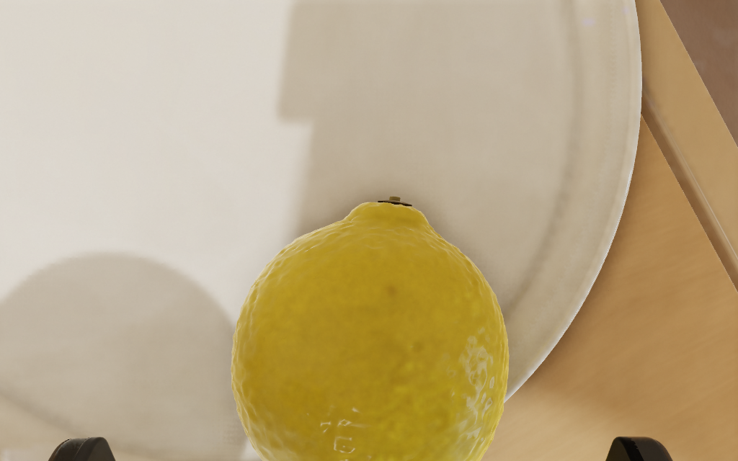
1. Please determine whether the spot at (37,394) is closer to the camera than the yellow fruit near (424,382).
No
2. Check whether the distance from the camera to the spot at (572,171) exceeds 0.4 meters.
No
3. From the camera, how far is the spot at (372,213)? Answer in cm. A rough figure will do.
About 12 centimeters
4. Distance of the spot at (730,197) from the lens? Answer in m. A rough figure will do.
About 0.17 meters
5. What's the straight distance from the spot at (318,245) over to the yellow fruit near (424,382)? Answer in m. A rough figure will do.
About 0.04 meters
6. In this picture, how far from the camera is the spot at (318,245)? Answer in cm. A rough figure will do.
About 11 centimeters
